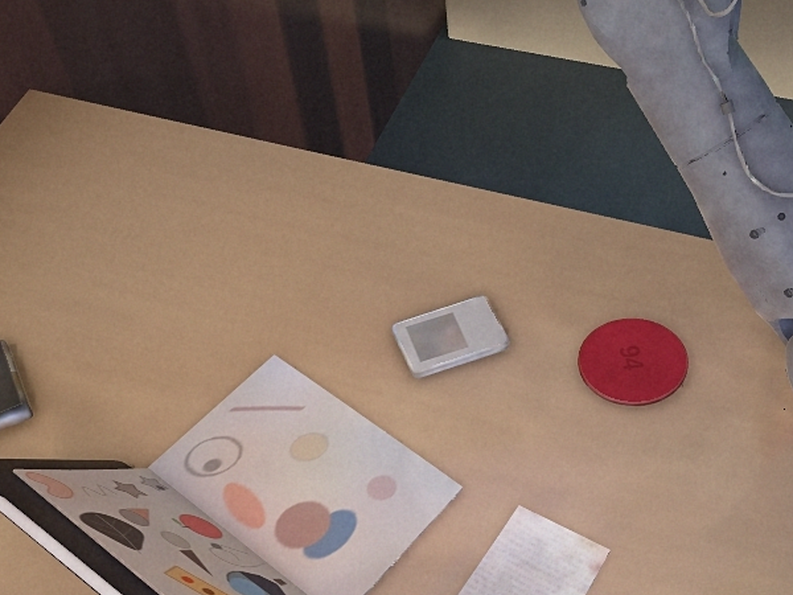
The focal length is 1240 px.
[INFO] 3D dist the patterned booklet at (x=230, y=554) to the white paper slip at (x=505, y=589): 21.1 cm
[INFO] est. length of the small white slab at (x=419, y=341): 9.0 cm
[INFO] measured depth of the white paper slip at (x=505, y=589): 94.0 cm
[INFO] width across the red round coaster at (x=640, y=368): 9.2 cm
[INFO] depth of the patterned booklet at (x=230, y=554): 94.9 cm
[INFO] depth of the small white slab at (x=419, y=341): 107.6 cm
